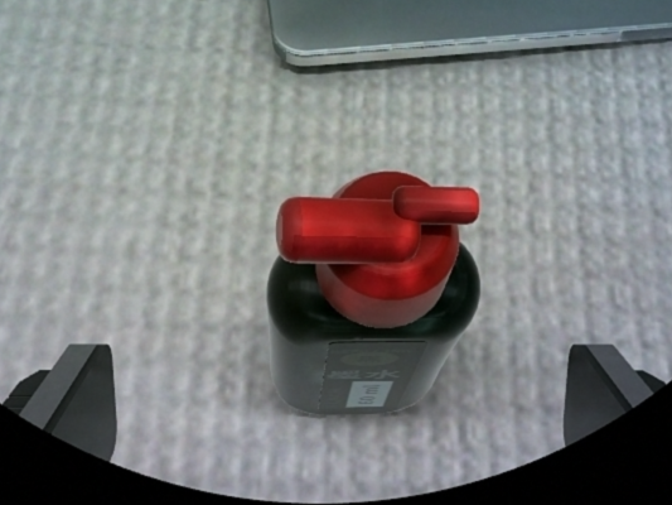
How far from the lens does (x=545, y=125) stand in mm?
308

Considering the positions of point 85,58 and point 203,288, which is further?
point 85,58

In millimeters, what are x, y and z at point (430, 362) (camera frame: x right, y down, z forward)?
(23, 27, 216)

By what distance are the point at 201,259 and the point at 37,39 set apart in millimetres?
106

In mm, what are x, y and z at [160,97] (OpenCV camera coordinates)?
(-61, -54, 305)

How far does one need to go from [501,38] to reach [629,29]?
4.7 centimetres

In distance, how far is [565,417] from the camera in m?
0.168

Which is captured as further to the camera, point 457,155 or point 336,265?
point 457,155

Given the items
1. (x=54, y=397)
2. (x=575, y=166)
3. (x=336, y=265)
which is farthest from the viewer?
(x=575, y=166)

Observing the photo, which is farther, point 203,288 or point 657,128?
point 657,128

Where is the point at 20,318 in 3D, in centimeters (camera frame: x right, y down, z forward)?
(-9.7, 2.0, 27.0)

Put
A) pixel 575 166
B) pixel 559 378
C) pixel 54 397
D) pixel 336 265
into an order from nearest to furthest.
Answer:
pixel 54 397 → pixel 336 265 → pixel 559 378 → pixel 575 166

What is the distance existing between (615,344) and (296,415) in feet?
0.334

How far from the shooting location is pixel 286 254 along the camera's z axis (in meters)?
0.163

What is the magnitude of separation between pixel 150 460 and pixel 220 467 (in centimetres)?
2.0

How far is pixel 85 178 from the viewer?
0.291 meters

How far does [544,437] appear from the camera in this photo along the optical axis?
26.3 cm

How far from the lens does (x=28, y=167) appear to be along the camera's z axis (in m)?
0.292

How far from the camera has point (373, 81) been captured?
31.3 centimetres

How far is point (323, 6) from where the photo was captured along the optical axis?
307 millimetres

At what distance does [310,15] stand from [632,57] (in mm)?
118

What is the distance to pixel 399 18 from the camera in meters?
0.308

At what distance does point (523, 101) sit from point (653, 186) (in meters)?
0.053
